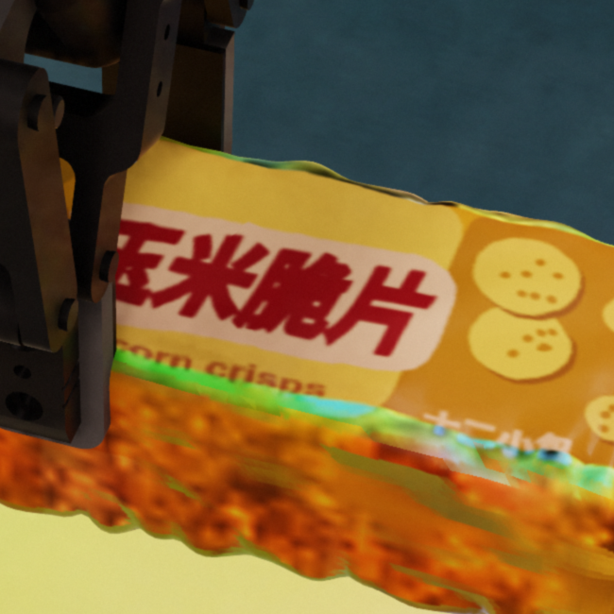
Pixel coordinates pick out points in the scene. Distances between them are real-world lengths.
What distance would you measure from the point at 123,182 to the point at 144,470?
60mm

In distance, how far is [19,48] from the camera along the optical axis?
1.347 feet

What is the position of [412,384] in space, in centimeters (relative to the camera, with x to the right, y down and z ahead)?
(1.7, 1.3, 47.3)

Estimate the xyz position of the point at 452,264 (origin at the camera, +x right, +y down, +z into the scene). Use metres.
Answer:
(0.025, -0.007, 0.494)

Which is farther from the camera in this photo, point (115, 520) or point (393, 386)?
point (115, 520)

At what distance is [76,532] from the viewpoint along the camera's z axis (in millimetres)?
780

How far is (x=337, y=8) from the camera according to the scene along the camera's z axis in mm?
954

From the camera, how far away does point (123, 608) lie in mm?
762

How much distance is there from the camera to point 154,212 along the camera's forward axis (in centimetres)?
49.9

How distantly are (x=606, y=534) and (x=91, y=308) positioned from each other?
0.089 meters

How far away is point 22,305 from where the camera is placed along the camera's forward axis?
0.427 metres

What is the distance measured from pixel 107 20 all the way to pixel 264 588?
0.360m

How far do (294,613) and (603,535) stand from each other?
30.5 centimetres

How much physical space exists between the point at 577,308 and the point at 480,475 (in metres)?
0.038

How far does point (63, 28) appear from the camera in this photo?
1.385ft

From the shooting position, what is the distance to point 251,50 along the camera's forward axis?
93.7 centimetres

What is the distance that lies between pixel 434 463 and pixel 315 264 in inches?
1.78

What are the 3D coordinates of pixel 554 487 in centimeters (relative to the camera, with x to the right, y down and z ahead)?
(3.9, 2.9, 46.4)

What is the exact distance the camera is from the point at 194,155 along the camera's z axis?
51.0cm
